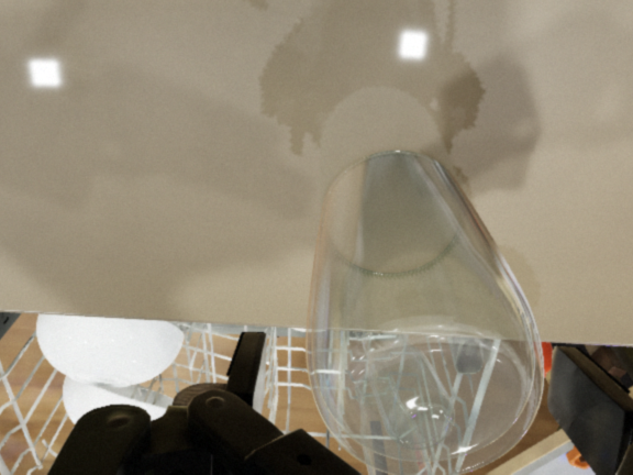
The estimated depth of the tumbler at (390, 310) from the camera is 13 centimeters.
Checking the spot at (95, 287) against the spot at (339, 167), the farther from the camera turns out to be the spot at (95, 287).
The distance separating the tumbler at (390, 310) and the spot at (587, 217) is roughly 15 centimeters.
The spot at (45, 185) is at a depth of 24 centimeters.
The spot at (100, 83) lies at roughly 21 centimeters from the camera.
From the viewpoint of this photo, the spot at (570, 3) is 19 centimeters away.
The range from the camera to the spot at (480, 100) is 21 centimeters.
